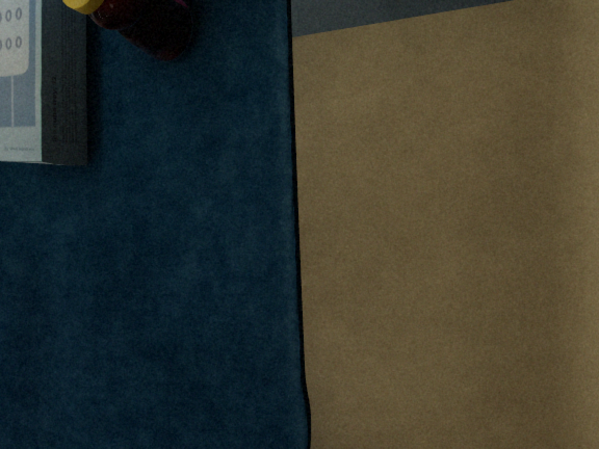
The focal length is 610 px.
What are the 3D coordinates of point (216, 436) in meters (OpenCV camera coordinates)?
(-0.079, 0.202, 0.575)

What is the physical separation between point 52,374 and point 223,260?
25.0 cm

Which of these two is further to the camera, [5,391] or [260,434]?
[5,391]

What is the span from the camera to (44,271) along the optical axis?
64.0 cm

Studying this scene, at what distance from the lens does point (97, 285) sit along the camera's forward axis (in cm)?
61.5

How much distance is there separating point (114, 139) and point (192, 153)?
0.091 metres

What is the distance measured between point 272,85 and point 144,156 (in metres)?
0.150

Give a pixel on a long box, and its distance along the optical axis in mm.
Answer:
[40, 117], 548 mm

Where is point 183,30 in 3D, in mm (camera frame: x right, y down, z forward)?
(-104, -174, 539)

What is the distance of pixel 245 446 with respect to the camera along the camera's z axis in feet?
1.852

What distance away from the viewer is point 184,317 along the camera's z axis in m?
0.580

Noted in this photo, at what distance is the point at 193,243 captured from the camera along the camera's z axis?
0.571m

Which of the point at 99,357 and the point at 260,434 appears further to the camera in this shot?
the point at 99,357

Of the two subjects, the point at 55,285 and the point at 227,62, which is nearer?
the point at 227,62

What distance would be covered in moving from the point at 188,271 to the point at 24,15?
0.931 ft

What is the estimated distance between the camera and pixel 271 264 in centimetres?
54.4

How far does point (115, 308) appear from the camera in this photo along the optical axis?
60.8 cm

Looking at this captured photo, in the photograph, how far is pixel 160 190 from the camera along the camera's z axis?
58.1 centimetres
